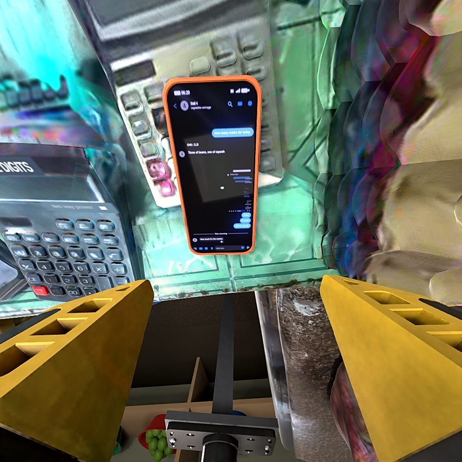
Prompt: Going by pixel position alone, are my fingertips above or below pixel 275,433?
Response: above

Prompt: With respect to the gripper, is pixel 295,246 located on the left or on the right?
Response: right

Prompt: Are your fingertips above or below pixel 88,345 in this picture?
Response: above

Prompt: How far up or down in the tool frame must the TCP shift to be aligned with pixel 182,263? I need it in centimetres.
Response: 7 centimetres down

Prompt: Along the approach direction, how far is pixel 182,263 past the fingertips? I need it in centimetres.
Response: 10 centimetres

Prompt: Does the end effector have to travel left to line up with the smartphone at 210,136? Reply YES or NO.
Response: YES

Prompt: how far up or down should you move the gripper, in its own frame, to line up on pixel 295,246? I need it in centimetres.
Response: 4 centimetres down

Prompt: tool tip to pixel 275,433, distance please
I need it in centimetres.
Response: 41 centimetres

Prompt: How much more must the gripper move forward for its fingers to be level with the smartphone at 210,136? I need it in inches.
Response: 4 inches

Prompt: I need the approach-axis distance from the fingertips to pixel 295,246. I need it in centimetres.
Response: 10 centimetres

